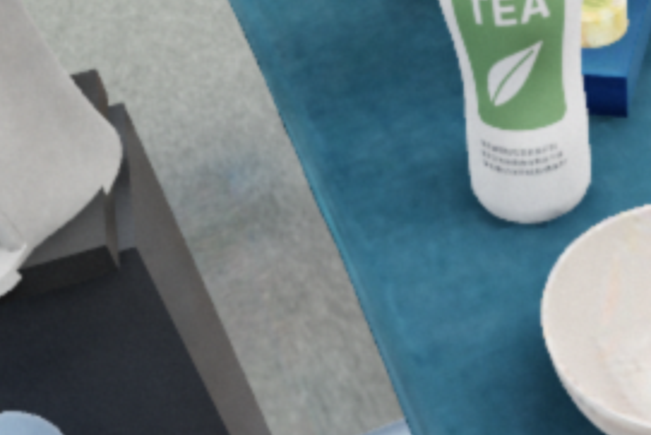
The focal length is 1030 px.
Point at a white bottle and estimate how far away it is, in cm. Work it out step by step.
Pixel: (517, 30)
Opposite edges: (446, 22), (580, 19)
Size in pixels = sqrt((580 - 446)^2 + (22 - 19)^2) = 134 px
Real size ≈ 5.9 cm
Depth = focal length * real size / size in pixels = 1030 * 5.9 / 134 = 45.4 cm
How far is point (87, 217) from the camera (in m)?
0.555
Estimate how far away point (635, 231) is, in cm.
44.9
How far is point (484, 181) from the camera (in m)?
0.520
